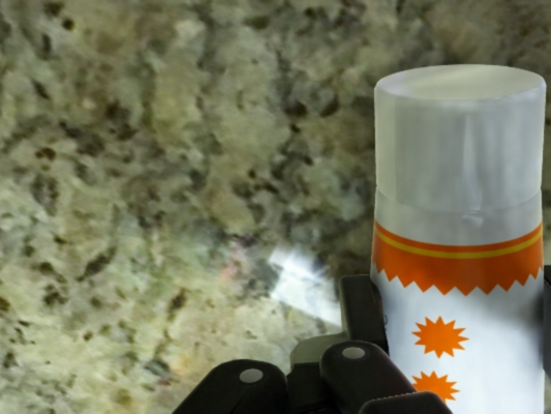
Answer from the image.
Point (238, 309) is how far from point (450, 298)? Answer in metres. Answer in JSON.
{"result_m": 0.063}
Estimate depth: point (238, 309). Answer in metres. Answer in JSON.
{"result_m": 0.187}
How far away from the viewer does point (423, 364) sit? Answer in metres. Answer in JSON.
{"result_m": 0.155}
